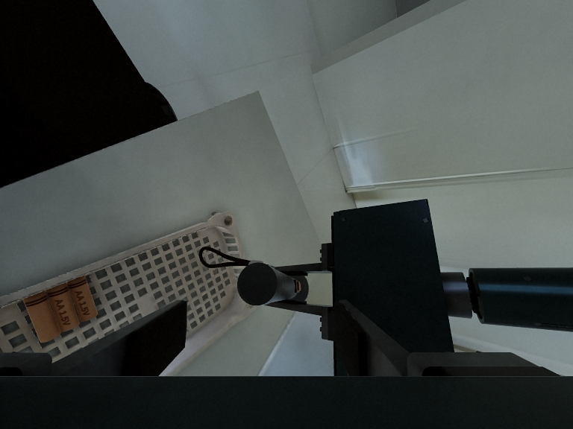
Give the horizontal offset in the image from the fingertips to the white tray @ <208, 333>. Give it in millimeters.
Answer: About 101 millimeters to the left.
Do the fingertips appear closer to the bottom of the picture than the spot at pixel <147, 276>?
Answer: Yes.
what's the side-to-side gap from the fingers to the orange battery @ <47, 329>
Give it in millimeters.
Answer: My estimate is 208 millimeters to the left.
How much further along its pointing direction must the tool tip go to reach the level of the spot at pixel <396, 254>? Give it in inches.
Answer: Approx. 2.4 inches.
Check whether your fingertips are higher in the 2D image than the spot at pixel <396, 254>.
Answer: No.
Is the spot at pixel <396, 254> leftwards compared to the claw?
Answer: No
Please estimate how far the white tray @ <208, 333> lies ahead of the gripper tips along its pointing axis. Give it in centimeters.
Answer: I'd say 21.7 centimeters.
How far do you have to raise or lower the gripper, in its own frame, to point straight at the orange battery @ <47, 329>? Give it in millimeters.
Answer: Go 39 millimeters down.
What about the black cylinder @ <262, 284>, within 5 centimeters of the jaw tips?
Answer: Yes
